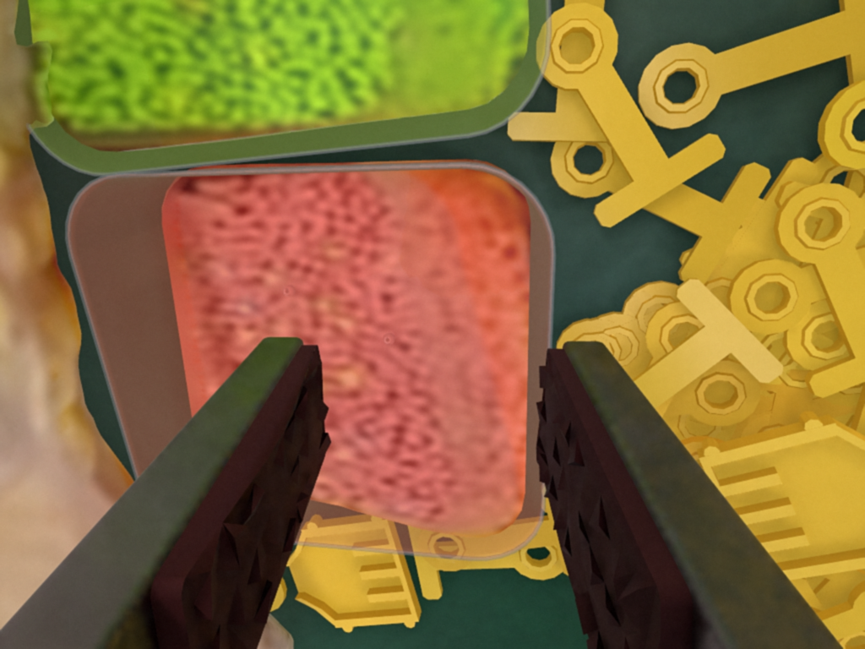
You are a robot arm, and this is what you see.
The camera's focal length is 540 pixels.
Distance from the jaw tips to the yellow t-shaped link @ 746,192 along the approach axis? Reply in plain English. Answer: 0.082 m along the approach axis.
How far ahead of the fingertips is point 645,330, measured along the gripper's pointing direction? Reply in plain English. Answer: 0.082 m in the pointing direction.
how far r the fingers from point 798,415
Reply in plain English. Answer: Around 0.134 m, I'd say.
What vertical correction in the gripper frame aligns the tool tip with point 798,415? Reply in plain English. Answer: Move the gripper 0.044 m down.
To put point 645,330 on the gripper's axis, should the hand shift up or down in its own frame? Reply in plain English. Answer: Move the gripper down.
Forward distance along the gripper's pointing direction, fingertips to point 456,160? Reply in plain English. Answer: Estimated 0.089 m.
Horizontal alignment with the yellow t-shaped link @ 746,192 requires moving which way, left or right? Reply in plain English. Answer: Right, judging by the image.
